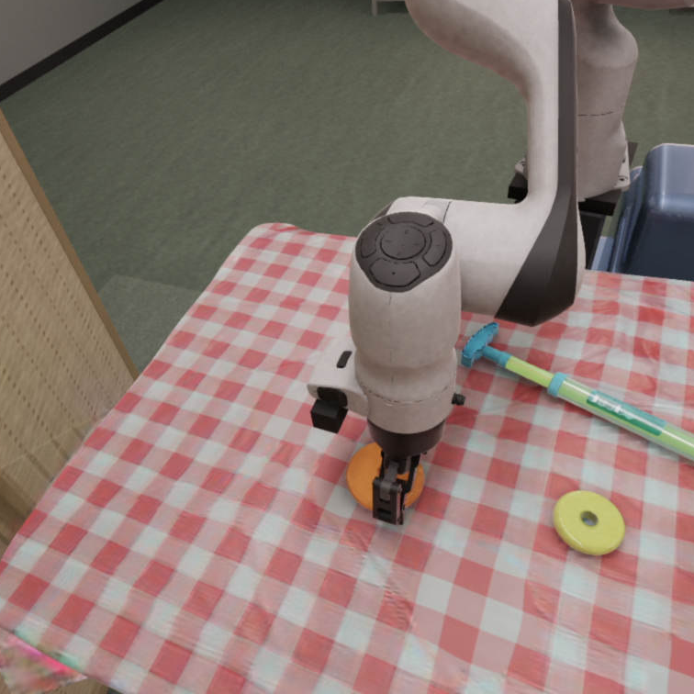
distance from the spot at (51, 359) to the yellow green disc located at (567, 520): 89.1cm.
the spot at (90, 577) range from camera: 61.1cm.
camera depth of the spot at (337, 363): 53.3cm.
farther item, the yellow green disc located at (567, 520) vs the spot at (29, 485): The spot at (29, 485).
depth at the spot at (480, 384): 75.2cm.
